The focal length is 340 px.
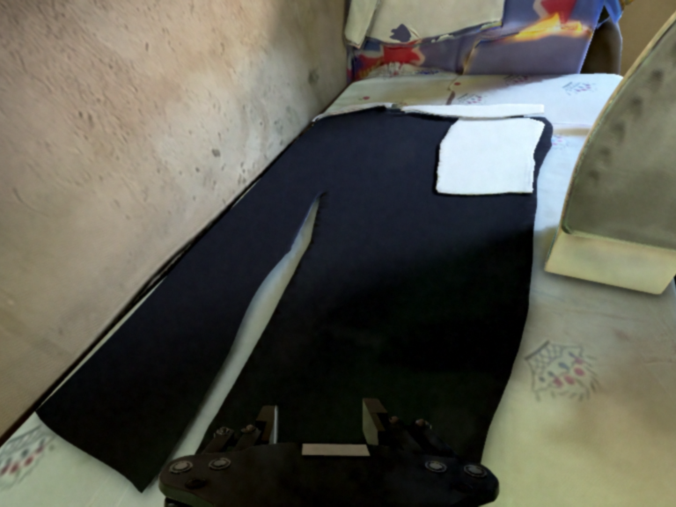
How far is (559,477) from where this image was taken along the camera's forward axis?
0.803 feet

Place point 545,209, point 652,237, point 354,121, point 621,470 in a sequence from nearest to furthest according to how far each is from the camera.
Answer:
point 621,470 → point 652,237 → point 545,209 → point 354,121

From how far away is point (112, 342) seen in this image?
354mm

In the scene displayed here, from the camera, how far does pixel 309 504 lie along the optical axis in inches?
3.07

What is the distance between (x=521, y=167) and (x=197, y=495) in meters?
0.525

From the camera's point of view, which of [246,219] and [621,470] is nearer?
[621,470]

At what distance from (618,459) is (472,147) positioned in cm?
41.9

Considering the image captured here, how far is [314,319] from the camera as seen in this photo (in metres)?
0.349

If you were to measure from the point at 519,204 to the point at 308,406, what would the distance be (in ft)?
1.130

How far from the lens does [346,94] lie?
0.777 metres

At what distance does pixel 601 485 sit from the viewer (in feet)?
0.787

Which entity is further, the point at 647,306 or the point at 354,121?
the point at 354,121

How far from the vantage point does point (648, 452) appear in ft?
0.824

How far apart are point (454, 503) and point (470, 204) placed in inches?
16.15

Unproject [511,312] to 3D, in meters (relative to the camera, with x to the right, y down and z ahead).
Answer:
(0.160, 0.055, 0.332)

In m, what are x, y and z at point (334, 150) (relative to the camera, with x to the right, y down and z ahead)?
(-0.009, -0.178, 0.593)

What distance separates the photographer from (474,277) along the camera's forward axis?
36.5 cm

